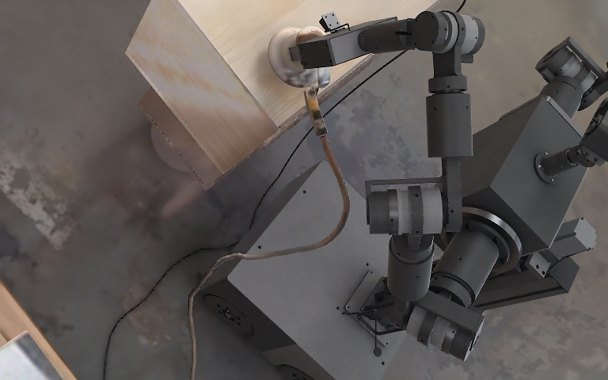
Comparing the copper-brown hose at (339, 175) with pixel (313, 258), the nearer to the camera is the copper-brown hose at (339, 175).
Comparing pixel (476, 152) with pixel (580, 150), the nearer to the camera is pixel (580, 150).
Comparing pixel (107, 350) with pixel (167, 49), the nearer to the camera is pixel (167, 49).
Comparing pixel (404, 323) with pixel (510, 125), the nearer to the camera is pixel (404, 323).
